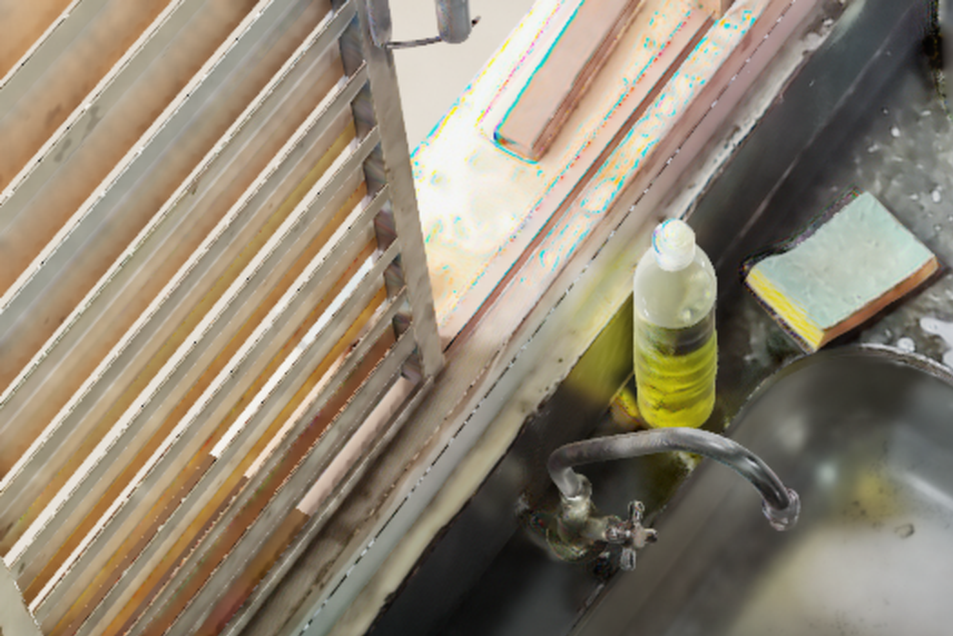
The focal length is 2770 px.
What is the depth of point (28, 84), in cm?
113.2
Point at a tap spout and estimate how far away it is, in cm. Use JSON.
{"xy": [783, 509], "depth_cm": 163.0}
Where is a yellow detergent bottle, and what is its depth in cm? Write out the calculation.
Position in the image: (679, 386)
Edge pixels: (633, 337), (717, 337)
Size in the image = 717 − 633 = 84 px
True size ≈ 5.4 cm
Distance = focal length × true size ÷ size in the image = 2770 × 5.4 ÷ 84 = 178.1 cm
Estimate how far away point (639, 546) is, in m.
1.798
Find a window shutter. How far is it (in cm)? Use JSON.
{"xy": [236, 77], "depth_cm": 132.4}
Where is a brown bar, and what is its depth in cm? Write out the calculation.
Position in the image: (605, 22)
Edge pixels: (544, 56), (584, 83)
Size in the image = √((584 − 544)² + (83 − 56)²) = 48 px
True size ≈ 3.1 cm
Distance = focal length × true size ÷ size in the image = 2770 × 3.1 ÷ 48 = 178.9 cm
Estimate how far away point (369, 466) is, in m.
1.688
